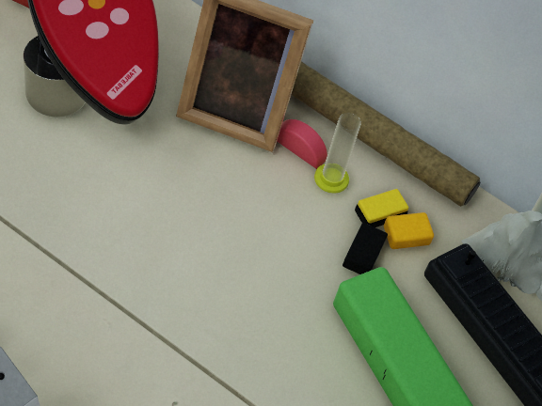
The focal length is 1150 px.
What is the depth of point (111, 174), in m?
1.261
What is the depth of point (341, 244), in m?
1.252
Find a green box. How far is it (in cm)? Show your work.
Position in the image: (404, 368)
Opposite edges: (370, 367), (426, 331)
Span in the image = sqrt((426 - 370)**2 + (367 - 331)**2) = 67 px
True span ~ 6.7 cm
Depth = focal length * true span / span in the image = 1150 * 6.7 / 67 = 115.0 cm
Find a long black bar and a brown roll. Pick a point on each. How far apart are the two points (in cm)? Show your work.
Long black bar: pixel (491, 309), depth ~ 118.4 cm
Brown roll: pixel (395, 135), depth ~ 129.9 cm
Offset across the image ~ 20.5 cm
Depth offset = 129.9 - 118.4 = 11.5 cm
Total distance = sqrt(offset across the image**2 + depth offset**2) = sqrt(20.5**2 + 11.5**2) = 23.5 cm
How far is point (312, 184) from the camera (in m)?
1.293
